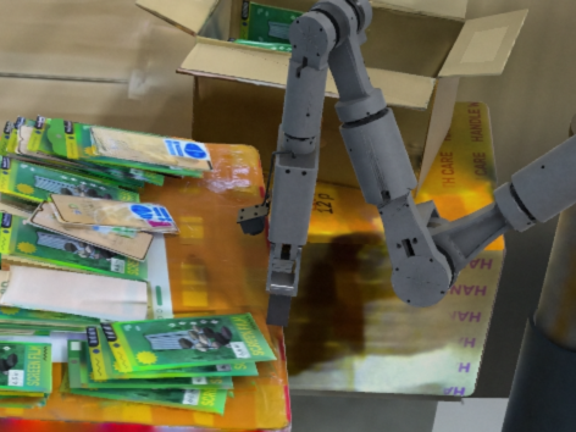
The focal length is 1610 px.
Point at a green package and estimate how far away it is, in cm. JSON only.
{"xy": [192, 337], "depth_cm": 187.1}
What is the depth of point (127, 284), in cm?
196.9
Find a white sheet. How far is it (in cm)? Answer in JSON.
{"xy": [46, 288], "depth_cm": 194.6}
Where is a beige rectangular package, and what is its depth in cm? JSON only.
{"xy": [121, 139], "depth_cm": 218.3}
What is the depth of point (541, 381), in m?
2.272
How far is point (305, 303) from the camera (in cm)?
245.0
